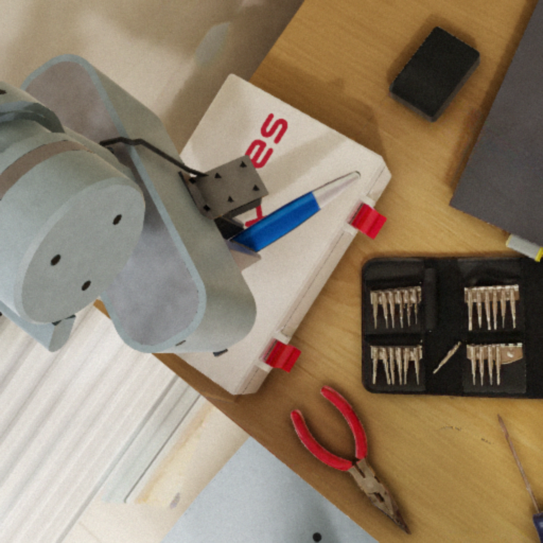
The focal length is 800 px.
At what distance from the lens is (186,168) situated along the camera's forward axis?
43.4 centimetres

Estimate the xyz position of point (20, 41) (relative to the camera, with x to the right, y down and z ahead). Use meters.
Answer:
(-0.170, -0.155, 0.539)

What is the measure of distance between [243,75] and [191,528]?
63.3 centimetres

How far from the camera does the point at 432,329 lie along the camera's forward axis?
0.61m

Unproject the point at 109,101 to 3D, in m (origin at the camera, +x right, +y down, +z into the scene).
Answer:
(-0.079, -0.083, 0.388)

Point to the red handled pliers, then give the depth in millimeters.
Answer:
(372, 485), 607 millimeters

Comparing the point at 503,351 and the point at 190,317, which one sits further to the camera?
the point at 503,351

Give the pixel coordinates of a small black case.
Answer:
(418, 79)

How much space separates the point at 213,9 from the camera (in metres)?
0.71

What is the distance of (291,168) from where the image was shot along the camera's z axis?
1.971 ft

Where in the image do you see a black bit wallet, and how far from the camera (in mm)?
[496, 297], 601 mm

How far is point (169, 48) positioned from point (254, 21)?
0.13 m

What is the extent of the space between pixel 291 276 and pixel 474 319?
14.4 cm

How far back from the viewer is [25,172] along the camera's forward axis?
0.706 ft

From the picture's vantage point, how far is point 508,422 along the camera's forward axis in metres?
0.59

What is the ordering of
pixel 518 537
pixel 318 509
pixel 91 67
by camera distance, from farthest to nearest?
1. pixel 318 509
2. pixel 518 537
3. pixel 91 67

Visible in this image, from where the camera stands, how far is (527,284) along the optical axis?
1.961 ft

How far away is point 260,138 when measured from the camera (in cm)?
61.0

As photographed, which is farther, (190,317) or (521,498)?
(521,498)

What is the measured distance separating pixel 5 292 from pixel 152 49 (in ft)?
1.61
